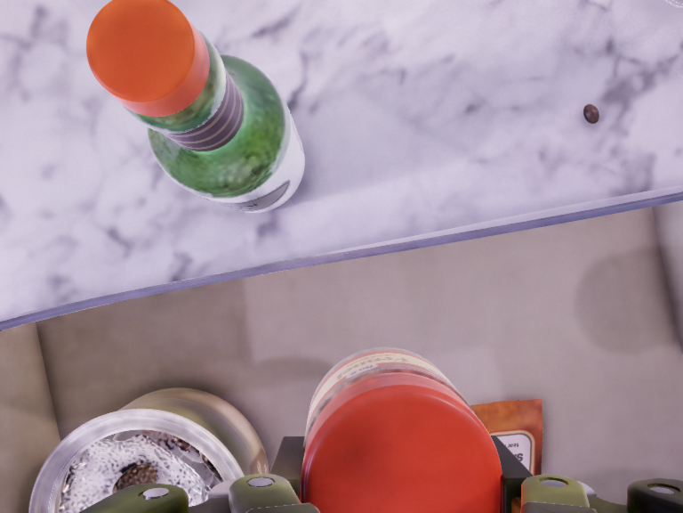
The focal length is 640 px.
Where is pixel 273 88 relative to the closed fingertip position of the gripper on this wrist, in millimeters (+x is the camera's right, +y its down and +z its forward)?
(-35, -112, 43)

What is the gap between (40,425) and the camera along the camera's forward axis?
29.5 centimetres

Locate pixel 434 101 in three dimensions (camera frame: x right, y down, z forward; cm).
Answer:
(4.5, -7.5, 31.2)

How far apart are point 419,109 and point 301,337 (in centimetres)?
12.4

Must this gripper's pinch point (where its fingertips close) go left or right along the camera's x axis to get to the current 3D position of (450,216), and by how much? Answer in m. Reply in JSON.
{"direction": "right", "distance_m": 0.040}

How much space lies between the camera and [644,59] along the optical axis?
0.312 meters

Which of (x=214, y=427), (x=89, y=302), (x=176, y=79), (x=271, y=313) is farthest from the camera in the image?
(x=271, y=313)

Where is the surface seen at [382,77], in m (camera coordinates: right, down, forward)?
(0.020, -0.087, 0.312)

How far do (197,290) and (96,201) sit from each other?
0.216 ft

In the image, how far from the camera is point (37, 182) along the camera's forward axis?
1.025ft

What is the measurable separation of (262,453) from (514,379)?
125 millimetres

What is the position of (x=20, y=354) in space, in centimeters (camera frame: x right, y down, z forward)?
(-14.5, 4.4, 29.1)

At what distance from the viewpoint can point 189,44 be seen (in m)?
0.134

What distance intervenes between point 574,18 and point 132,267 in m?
0.246

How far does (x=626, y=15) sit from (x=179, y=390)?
0.278m

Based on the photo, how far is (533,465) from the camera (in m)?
0.306

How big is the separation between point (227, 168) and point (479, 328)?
0.158 metres

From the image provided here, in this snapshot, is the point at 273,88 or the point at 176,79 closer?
the point at 176,79

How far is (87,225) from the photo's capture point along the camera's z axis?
313mm

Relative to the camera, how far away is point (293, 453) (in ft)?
0.493

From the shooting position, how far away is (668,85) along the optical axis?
0.312 meters

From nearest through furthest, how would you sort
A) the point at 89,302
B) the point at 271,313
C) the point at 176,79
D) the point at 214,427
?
the point at 176,79 → the point at 89,302 → the point at 214,427 → the point at 271,313

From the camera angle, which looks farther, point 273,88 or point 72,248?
point 72,248

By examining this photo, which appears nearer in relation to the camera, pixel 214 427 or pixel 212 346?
pixel 214 427

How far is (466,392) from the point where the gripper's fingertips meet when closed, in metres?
0.148

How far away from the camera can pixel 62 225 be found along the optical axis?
313 millimetres

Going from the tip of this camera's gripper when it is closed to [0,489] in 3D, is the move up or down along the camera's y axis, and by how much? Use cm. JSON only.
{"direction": "down", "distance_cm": 3.6}
